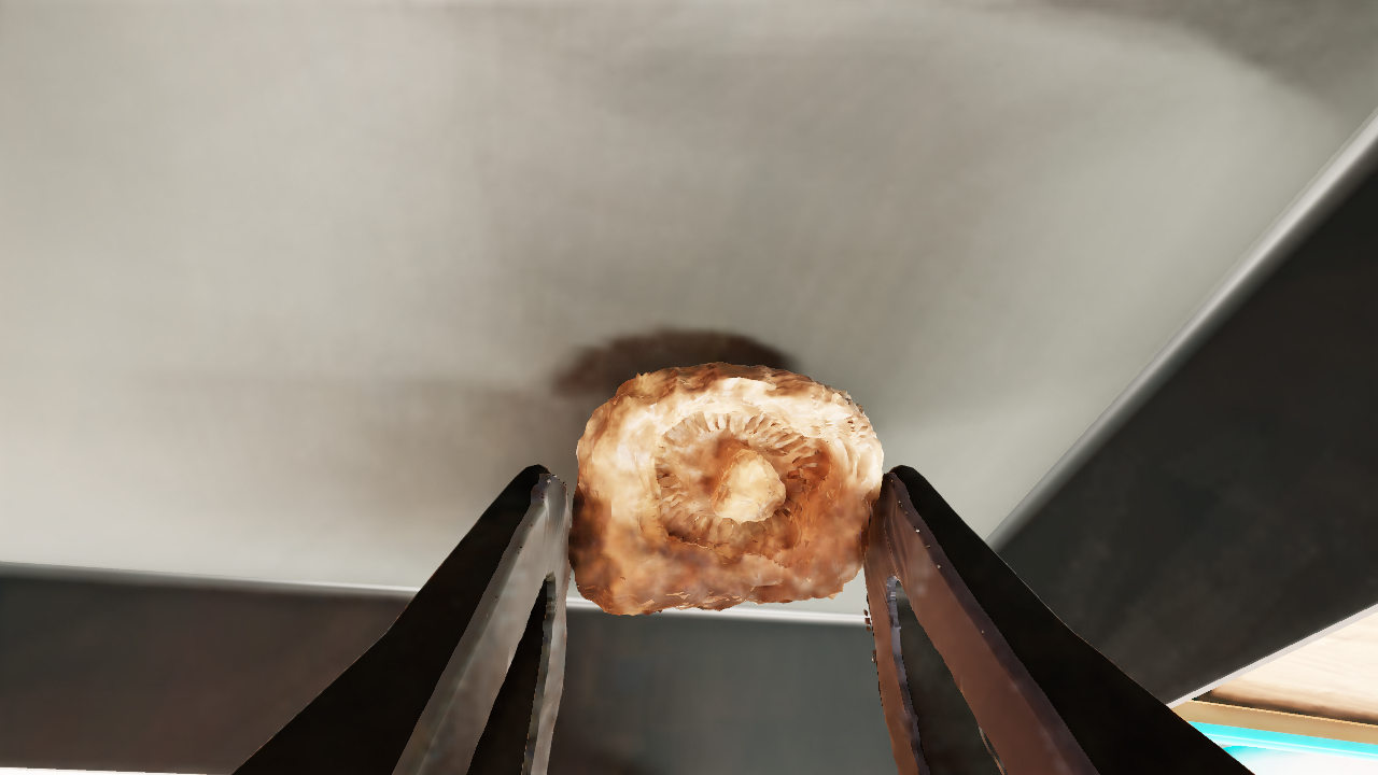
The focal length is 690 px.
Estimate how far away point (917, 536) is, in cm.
8.0
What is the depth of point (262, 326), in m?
0.108
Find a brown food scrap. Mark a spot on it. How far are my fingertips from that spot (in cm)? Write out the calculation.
Where the fingertips would meet: pixel (719, 495), depth ≈ 9.9 cm
Brown food scrap: pixel (769, 446), depth ≈ 10.0 cm
Ahead = object depth - fingertip depth = 10.0 - 9.9 = 0.1 cm
Right of the fingertips ≈ 0.7 cm
Down from the fingertips ≈ -0.7 cm
Straight-line distance = sqrt(ahead^2 + right^2 + down^2) = sqrt(0.1^2 + 0.7^2 + (-0.7)^2) = 1.0 cm
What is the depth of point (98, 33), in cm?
7.5
